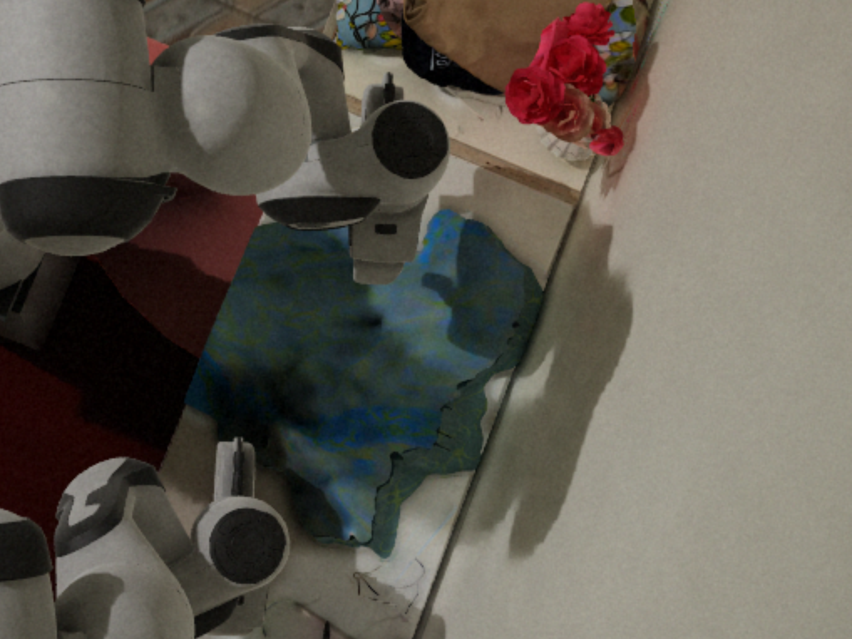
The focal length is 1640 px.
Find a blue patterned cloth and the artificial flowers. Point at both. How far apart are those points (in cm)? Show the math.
Blue patterned cloth: at (293, 370), depth ≈ 178.5 cm
Artificial flowers: at (546, 86), depth ≈ 165.0 cm
Offset across the image ≈ 39.1 cm
Depth offset = 178.5 - 165.0 = 13.5 cm
Straight-line distance = √(offset across the image² + depth offset²) = √(39.1² + 13.5²) = 41.4 cm
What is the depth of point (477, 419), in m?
1.837
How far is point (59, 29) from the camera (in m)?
1.080
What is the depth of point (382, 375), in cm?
177.8
